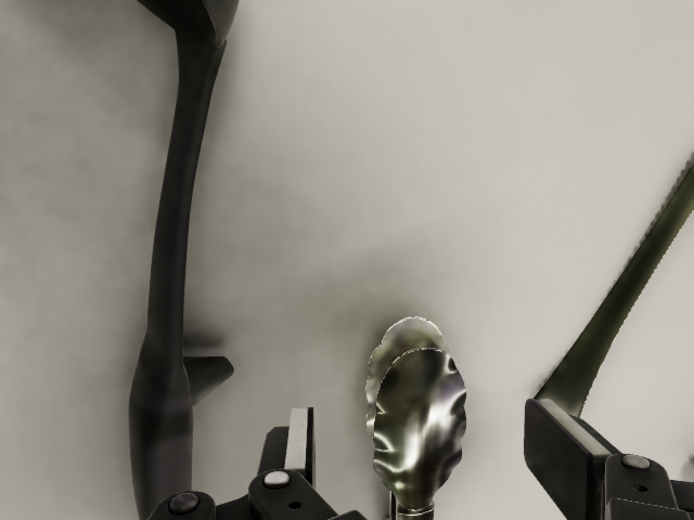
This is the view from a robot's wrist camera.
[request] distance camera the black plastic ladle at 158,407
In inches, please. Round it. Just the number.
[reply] 7
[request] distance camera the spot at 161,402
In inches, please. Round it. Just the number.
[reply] 7
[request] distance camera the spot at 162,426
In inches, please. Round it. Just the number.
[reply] 7
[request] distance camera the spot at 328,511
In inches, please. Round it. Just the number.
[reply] 4
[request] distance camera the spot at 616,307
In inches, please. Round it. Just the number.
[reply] 8
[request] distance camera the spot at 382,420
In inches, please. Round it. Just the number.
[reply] 7
